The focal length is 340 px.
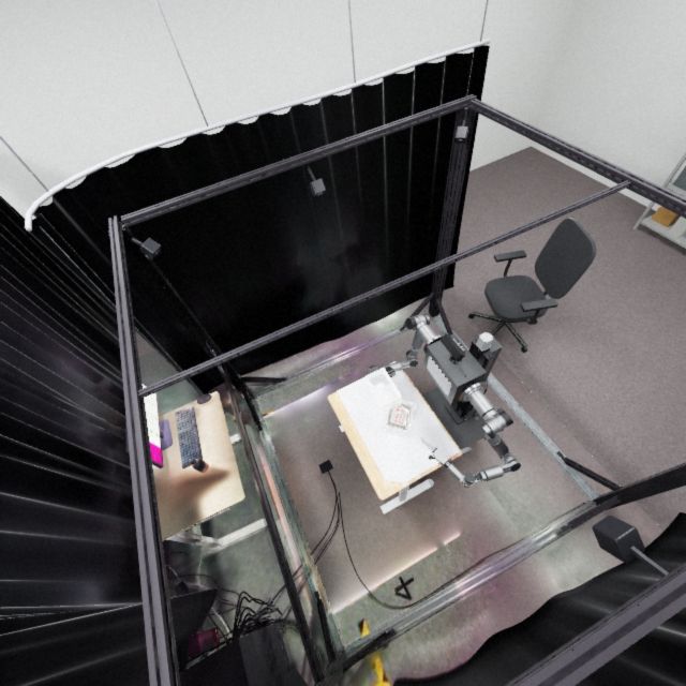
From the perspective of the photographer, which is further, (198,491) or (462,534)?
(462,534)

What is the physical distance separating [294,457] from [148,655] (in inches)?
87.79

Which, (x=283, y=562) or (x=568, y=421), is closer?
(x=283, y=562)

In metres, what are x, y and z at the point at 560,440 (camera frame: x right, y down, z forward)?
(1.747, 0.781, 2.726)

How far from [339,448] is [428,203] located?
221.4 centimetres

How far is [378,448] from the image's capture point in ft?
7.251

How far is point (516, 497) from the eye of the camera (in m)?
2.531

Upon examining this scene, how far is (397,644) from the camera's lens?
2147mm

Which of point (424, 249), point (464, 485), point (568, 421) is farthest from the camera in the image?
point (424, 249)

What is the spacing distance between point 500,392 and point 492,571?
4.469 feet

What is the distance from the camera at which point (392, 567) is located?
237.7 centimetres

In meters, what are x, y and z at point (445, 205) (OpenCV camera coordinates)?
(0.765, -1.030, 2.532)

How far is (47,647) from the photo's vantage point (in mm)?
1272

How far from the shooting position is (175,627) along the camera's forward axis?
1.987 meters

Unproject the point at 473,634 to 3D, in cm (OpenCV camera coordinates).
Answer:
(82.0, 183.3, 213.3)

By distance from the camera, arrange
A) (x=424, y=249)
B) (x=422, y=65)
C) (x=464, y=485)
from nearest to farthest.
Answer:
(x=464, y=485), (x=422, y=65), (x=424, y=249)

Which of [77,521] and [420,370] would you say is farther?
[420,370]

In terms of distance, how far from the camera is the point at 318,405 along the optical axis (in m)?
3.144

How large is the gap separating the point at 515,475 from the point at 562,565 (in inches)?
23.61

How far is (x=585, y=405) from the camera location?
9.373 feet

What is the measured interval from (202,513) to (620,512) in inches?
111.81

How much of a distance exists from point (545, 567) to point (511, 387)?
4.424 ft

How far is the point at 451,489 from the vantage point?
8.579ft
